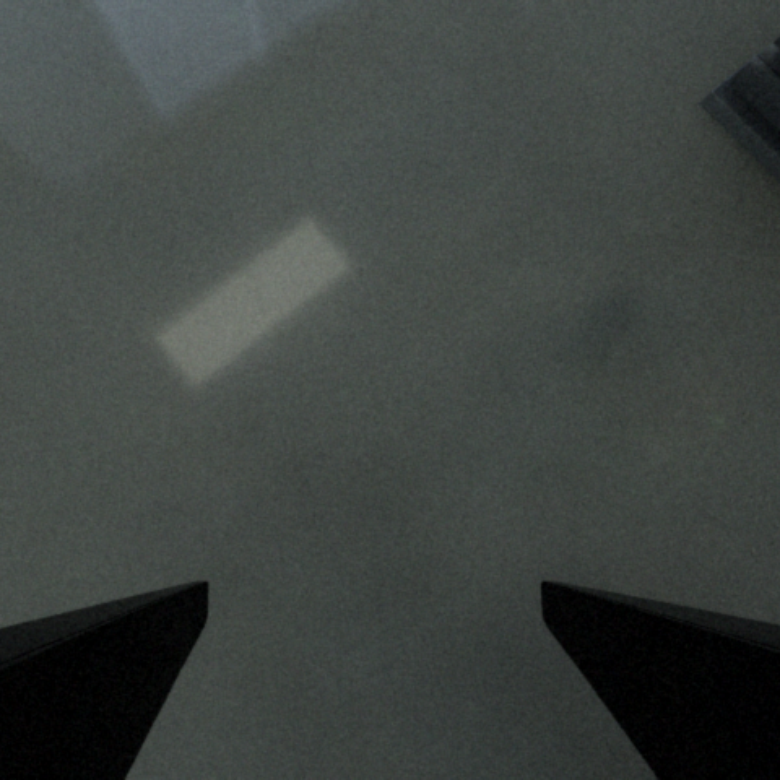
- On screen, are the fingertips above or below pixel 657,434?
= below
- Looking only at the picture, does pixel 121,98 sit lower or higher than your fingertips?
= higher
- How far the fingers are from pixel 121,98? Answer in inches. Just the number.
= 11.9
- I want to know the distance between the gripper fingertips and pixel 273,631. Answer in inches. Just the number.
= 4.9
